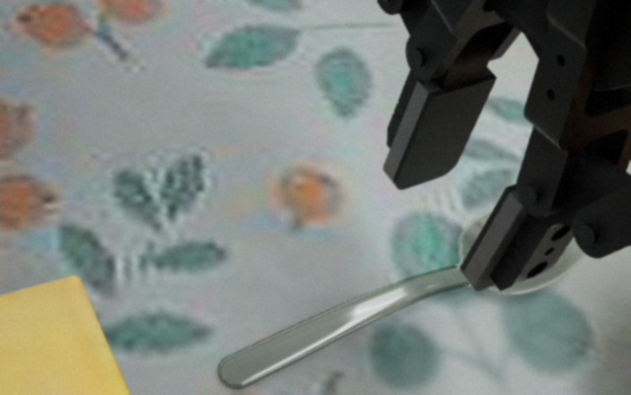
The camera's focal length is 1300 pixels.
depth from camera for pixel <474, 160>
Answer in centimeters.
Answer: About 42.9cm.
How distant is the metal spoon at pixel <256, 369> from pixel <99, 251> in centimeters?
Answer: The distance is about 5.9cm.
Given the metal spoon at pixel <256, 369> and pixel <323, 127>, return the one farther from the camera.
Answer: The more distant is pixel <323, 127>.
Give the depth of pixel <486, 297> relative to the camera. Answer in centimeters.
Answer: Estimated at 39.3cm.
